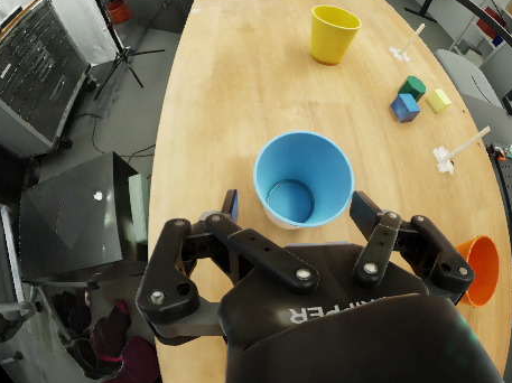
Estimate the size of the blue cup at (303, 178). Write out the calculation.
Physical size ≈ 7.7 cm
Endpoints: (282, 133), (324, 224)
Apparent size = √((324 - 282)² + (224 - 133)²) = 100 px
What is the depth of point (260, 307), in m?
0.06
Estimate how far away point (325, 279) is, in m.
0.07
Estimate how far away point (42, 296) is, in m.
0.59
